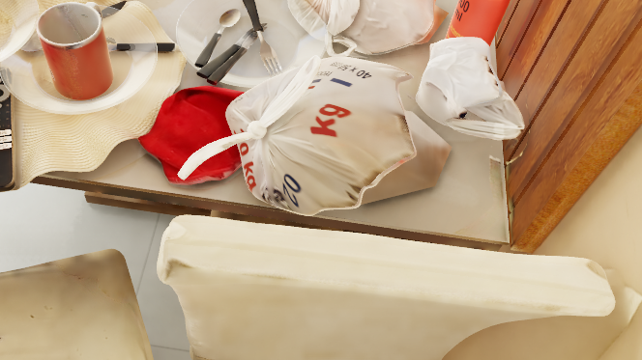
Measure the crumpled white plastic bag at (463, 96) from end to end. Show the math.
Actual size ≈ 14.1 cm
Edge pixels: (438, 42), (483, 137)
Size in the image = √((483 - 438)² + (137 - 42)²) = 105 px
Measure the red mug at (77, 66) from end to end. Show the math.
Actual size ≈ 12.9 cm
Edge pixels: (65, 3), (84, 100)
Size in the image = √((84 - 65)² + (100 - 3)²) = 99 px
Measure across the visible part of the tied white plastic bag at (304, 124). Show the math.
Actual size ≈ 18.0 cm
Edge pixels: (289, 70), (328, 209)
Size in the image = √((328 - 289)² + (209 - 70)²) = 144 px
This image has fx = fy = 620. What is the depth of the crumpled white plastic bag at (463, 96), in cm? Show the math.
Distance from the camera = focal length · actual size / size in the image = 620 · 14.1 / 105 = 83.3 cm
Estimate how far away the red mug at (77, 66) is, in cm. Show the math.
Distance from the camera = focal length · actual size / size in the image = 620 · 12.9 / 99 = 80.8 cm
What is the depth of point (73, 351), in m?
1.030
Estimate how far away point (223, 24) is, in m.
0.965
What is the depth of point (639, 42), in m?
0.558
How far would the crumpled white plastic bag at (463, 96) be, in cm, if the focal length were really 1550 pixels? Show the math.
Distance from the camera = focal length · actual size / size in the image = 1550 · 14.1 / 105 = 208.1 cm
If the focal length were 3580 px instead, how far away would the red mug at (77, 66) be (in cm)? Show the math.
Distance from the camera = focal length · actual size / size in the image = 3580 · 12.9 / 99 = 466.5 cm
